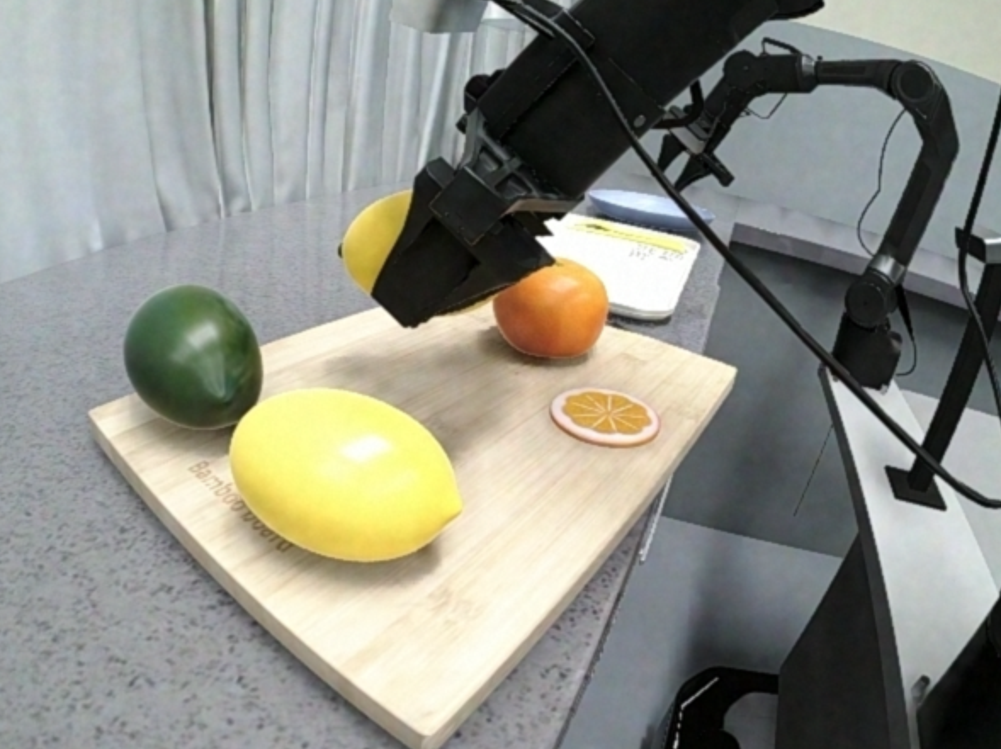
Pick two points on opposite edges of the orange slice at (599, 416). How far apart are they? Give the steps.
Actual size ≈ 5.8 cm
Endpoints: (549, 408), (661, 426)
Size in pixels = sqrt((661 - 549)^2 + (426 - 408)^2) = 113 px
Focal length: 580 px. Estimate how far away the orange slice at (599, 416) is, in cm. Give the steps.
Distance from the camera = focal length * actual size / size in pixels = 580 * 5.8 / 113 = 29.8 cm
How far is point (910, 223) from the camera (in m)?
0.596
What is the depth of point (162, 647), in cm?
15.4
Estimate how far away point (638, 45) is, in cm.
18.4
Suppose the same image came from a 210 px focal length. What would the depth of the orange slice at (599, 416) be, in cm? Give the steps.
Distance from the camera = focal length * actual size / size in pixels = 210 * 5.8 / 113 = 10.8 cm
